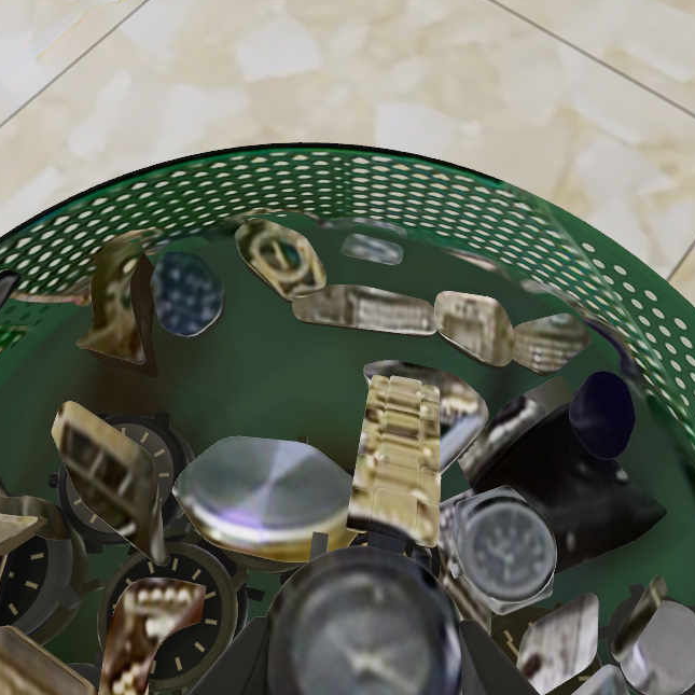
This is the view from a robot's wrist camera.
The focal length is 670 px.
The estimated depth of the watch component at pixel 115,469 from the camera is 0.17 metres.
Of the surface at 680,683 and the angular gold watch at pixel 280,261, the more remote from the camera is the angular gold watch at pixel 280,261.
The picture puts the surface at 561,586 at a depth of 0.18 metres.
From where the picture was taken, the surface at 300,299 is about 0.21 metres away.
